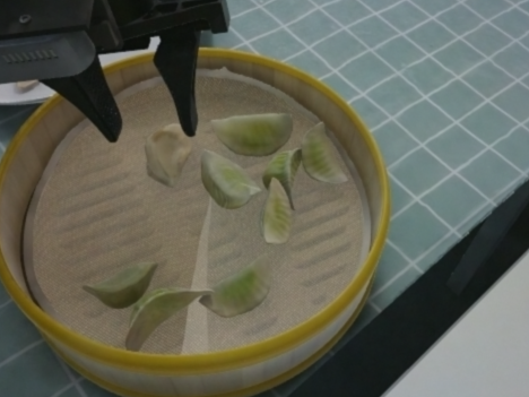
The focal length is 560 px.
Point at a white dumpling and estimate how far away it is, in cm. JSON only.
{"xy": [165, 157], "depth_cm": 40.5}
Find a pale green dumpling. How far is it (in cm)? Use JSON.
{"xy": [234, 190], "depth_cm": 38.7}
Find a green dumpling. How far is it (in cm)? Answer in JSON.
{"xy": [249, 286], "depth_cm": 35.8}
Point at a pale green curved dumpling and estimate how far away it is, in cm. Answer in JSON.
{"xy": [257, 132], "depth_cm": 42.7}
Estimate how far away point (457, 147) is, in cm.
49.8
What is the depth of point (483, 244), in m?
1.088
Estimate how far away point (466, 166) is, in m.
0.485
